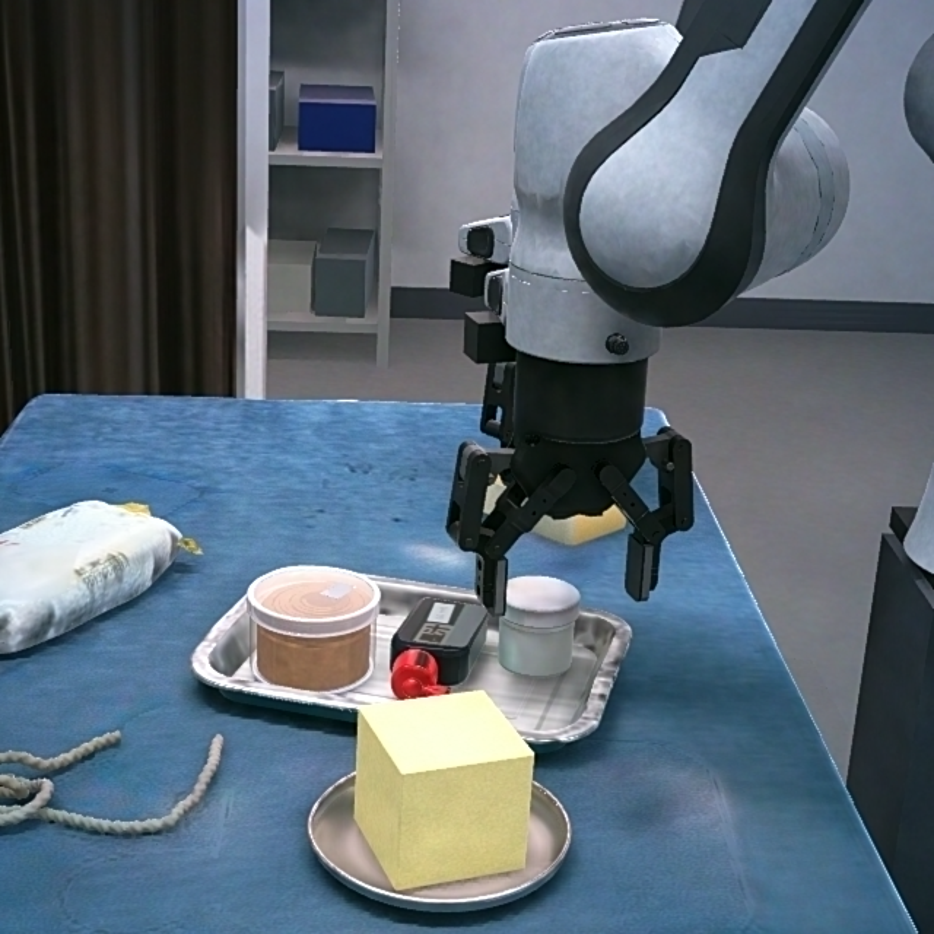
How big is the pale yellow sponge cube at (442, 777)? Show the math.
Physical size ≈ 9.5 cm
Edges: (432, 696), (456, 879)
Apparent size = √((456 − 432)² + (879 − 696)²) = 185 px
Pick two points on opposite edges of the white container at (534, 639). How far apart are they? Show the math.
Physical size ≈ 6.7 cm
Edges: (529, 676), (545, 576)
Apparent size = √((545 − 529)² + (676 − 576)²) = 101 px
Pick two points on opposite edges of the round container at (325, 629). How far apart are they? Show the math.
Physical size ≈ 7.8 cm
Edges: (249, 623), (376, 634)
Apparent size = √((376 − 249)² + (634 − 623)²) = 127 px
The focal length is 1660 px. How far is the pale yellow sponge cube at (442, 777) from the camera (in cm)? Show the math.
Distance from the camera = focal length × physical size ÷ apparent size = 1660 × 9.5 ÷ 185 = 85.2 cm
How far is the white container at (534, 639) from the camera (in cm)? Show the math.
Distance from the camera = focal length × physical size ÷ apparent size = 1660 × 6.7 ÷ 101 = 110.1 cm
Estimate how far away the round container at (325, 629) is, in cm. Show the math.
Distance from the camera = focal length × physical size ÷ apparent size = 1660 × 7.8 ÷ 127 = 102.0 cm
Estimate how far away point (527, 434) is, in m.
0.937
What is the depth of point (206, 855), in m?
0.848
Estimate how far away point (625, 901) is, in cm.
82.8
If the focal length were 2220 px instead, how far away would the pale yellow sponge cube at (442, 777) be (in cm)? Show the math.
Distance from the camera = focal length × physical size ÷ apparent size = 2220 × 9.5 ÷ 185 = 114.0 cm
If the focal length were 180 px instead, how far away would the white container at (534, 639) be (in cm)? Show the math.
Distance from the camera = focal length × physical size ÷ apparent size = 180 × 6.7 ÷ 101 = 11.9 cm
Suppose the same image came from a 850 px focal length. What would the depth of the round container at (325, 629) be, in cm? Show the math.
Distance from the camera = focal length × physical size ÷ apparent size = 850 × 7.8 ÷ 127 = 52.2 cm
